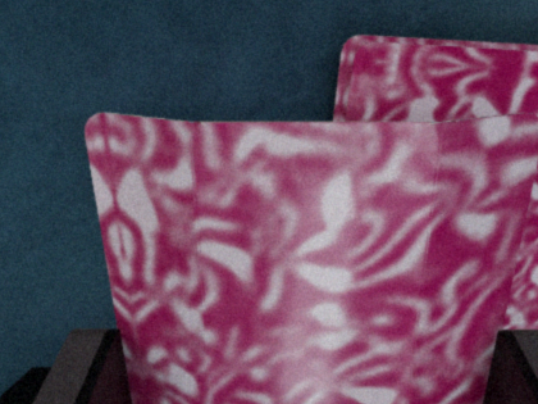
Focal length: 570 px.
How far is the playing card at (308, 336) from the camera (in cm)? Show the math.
True size: about 5.3 cm
Endpoints: (121, 336), (496, 337)
Size in the image = sqrt((496 - 121)^2 + (337 - 336)^2) = 375 px
Distance from the camera = focal length * true size / size in the image = 570 * 5.3 / 375 = 8.1 cm
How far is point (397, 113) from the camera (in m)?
0.104
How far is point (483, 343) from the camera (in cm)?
8.1
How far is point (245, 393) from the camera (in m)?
0.081
